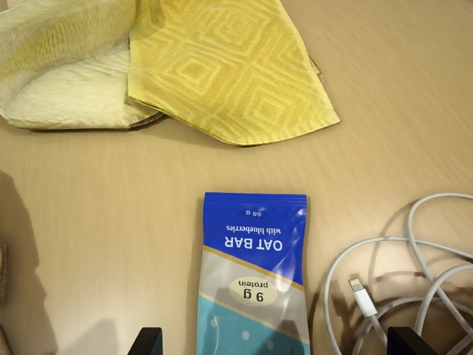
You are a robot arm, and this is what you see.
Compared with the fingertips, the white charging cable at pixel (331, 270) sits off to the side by 48 millimetres to the right.
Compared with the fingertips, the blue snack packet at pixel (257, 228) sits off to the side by 1 millimetre to the left.
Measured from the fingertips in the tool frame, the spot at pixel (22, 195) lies 179 millimetres to the left, 45 millimetres up and 81 millimetres forward.
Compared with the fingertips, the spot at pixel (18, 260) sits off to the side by 164 millimetres to the left.
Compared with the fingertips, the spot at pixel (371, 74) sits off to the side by 122 millimetres to the right.
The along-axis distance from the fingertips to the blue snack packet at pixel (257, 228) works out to 54 millimetres.
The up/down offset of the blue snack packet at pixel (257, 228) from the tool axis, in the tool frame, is 28 millimetres up.
